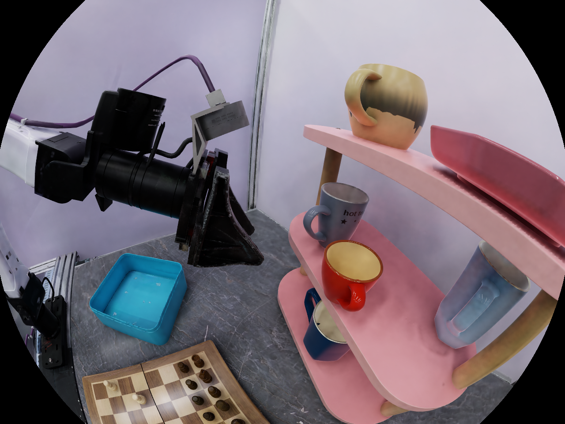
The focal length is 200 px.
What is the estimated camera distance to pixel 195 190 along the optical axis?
0.17 metres

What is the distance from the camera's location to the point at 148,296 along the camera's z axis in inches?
14.10

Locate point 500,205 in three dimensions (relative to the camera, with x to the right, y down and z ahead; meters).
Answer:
(0.132, -0.004, 0.069)

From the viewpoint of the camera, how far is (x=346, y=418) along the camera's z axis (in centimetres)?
17.7

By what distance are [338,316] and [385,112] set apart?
219mm

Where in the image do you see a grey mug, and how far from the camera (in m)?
(346, 203), 0.238 m

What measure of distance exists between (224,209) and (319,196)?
0.729 feet

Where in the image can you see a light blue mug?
(481, 298)

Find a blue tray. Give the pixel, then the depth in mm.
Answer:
(146, 291), 368 mm

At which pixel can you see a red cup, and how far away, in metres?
(355, 263), 0.224 metres

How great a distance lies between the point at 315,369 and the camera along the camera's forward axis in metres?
0.26

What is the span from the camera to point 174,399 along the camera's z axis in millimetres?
175

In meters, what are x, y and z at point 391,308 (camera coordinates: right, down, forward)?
(0.133, 0.118, 0.198)

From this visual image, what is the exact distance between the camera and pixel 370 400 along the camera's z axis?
0.652 ft

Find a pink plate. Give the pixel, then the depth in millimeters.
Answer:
[484,163], 60 millimeters

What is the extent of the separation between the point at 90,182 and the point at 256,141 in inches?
24.01

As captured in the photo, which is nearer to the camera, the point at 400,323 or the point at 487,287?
the point at 487,287

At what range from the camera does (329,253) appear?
0.700ft

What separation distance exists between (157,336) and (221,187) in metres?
0.31

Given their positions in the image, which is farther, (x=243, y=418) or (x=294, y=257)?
(x=294, y=257)

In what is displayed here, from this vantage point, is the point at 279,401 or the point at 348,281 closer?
the point at 348,281

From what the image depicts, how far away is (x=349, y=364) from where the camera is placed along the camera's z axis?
26.7 centimetres
